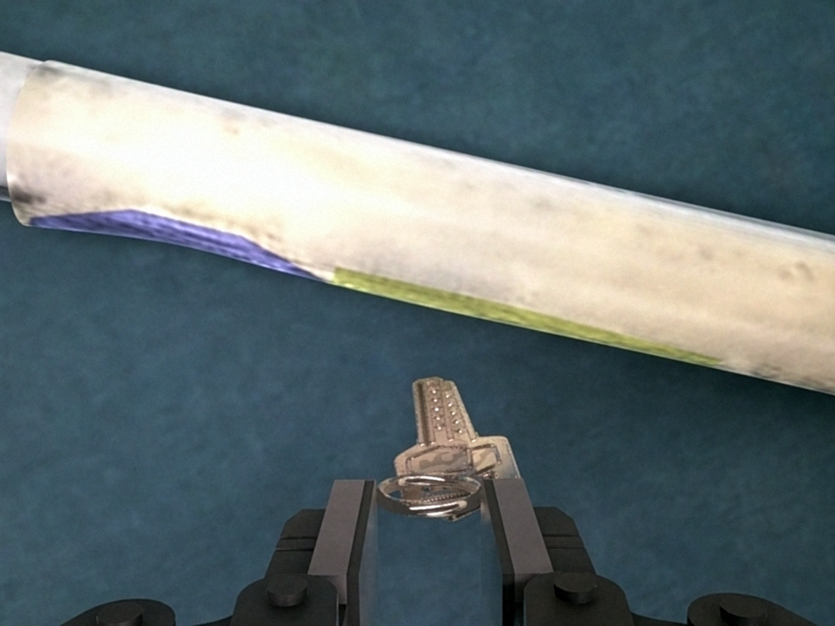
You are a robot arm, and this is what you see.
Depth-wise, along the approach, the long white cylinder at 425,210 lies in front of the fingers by 0.065 metres.
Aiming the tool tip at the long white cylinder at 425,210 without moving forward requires 0.001 metres to the left and 0.050 metres up.
